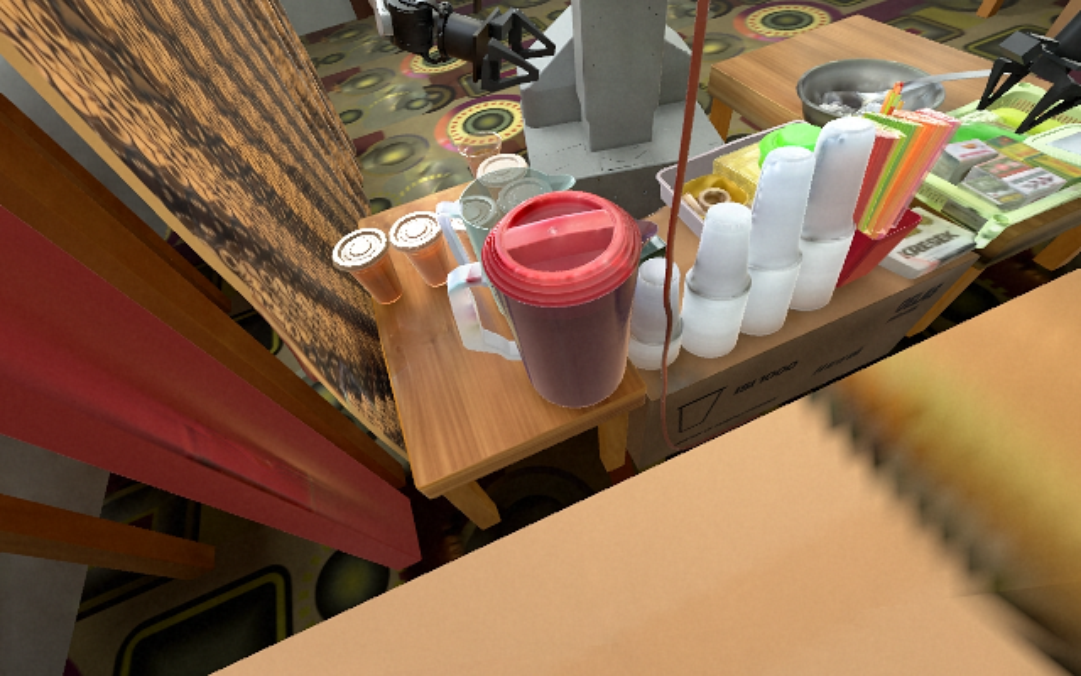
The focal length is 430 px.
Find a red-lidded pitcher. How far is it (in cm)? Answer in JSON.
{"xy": [592, 340], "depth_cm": 46.6}
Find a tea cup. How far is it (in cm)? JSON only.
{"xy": [434, 261], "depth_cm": 73.5}
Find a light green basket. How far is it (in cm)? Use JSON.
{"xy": [1000, 217], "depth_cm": 68.4}
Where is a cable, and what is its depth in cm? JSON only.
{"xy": [669, 247], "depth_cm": 38.9}
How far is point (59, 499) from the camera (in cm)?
92.6
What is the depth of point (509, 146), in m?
1.683
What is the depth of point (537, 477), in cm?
91.0
